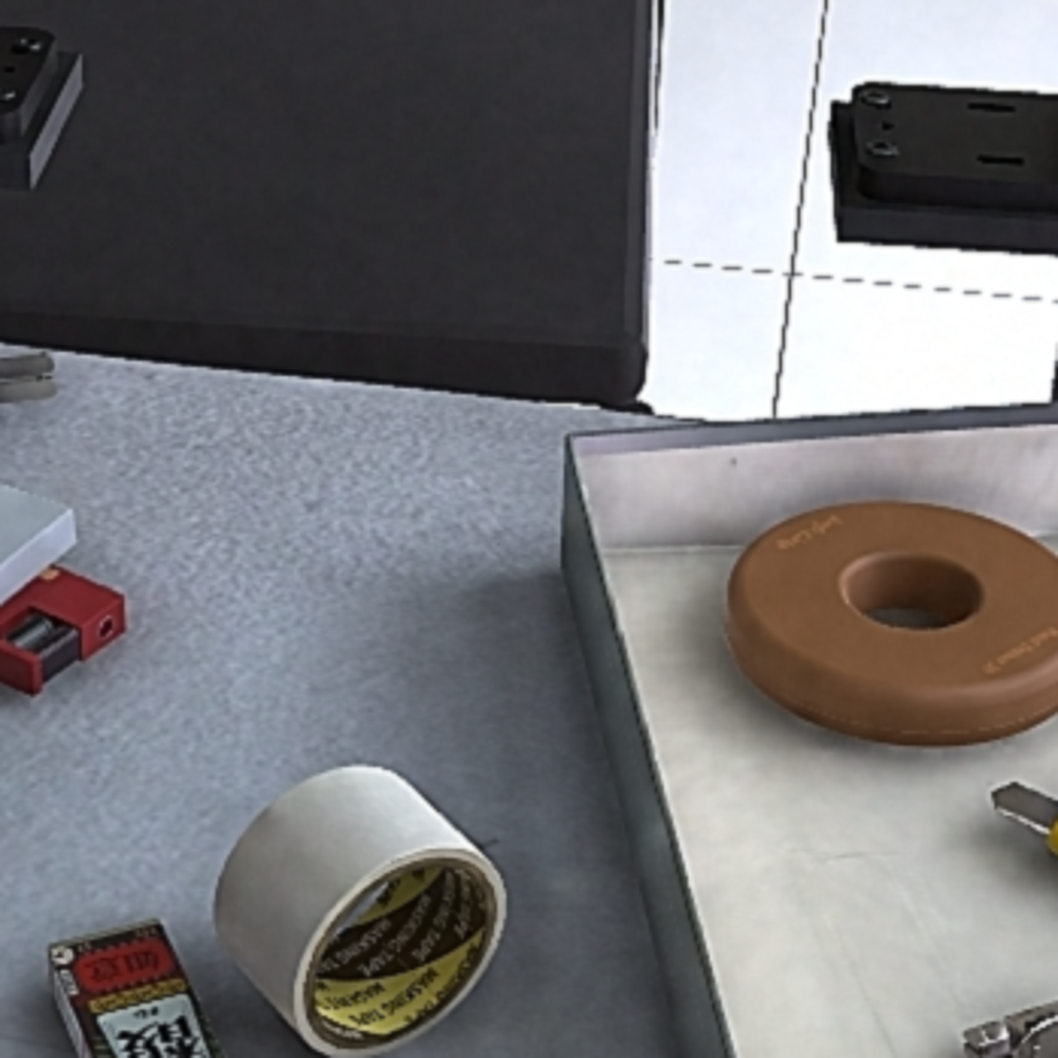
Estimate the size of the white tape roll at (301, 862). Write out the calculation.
True size ≈ 5.7 cm
Opposite edges: (260, 814), (454, 1007)
Apparent size = √((454 − 260)² + (1007 − 814)²) = 274 px
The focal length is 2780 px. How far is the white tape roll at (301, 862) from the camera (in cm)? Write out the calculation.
Depth = focal length × true size / apparent size = 2780 × 5.7 / 274 = 57.8 cm
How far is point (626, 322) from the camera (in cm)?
106.6
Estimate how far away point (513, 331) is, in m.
1.057
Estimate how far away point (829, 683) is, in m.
0.633
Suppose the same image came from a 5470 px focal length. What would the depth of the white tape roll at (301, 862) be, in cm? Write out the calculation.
Depth = focal length × true size / apparent size = 5470 × 5.7 / 274 = 113.8 cm
